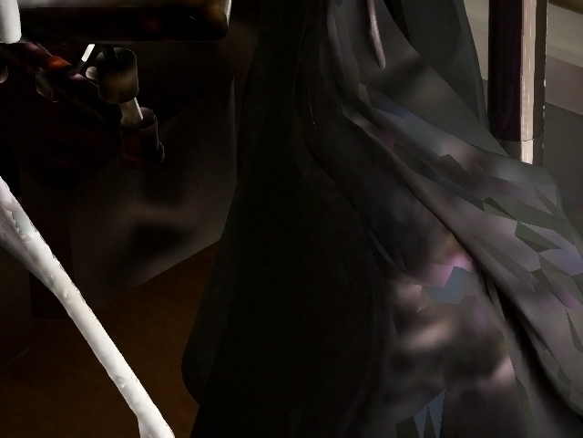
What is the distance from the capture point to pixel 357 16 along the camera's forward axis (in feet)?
2.917

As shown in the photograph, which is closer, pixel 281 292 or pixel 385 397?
pixel 385 397

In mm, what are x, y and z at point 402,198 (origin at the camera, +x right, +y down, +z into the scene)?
(42, -8, 857)

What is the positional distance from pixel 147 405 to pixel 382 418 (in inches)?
5.87

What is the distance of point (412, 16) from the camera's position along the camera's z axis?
0.953m

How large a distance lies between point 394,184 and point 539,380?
0.304ft

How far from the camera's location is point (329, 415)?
3.206 ft

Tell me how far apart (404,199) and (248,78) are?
0.350 meters

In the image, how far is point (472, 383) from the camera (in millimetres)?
837

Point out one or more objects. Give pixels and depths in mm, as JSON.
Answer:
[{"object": "white clothes hanger", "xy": [15, 228], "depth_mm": 749}]

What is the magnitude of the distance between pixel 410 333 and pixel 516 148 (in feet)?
0.591

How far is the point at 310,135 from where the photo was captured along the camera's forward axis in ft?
3.002

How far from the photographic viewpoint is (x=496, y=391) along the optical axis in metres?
0.834

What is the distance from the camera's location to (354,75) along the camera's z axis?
87.6 cm

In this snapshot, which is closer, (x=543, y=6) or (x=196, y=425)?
(x=543, y=6)

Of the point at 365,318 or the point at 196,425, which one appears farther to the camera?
the point at 196,425

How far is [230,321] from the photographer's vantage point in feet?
3.585

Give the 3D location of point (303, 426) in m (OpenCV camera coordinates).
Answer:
(0.006, 0.093, 1.009)
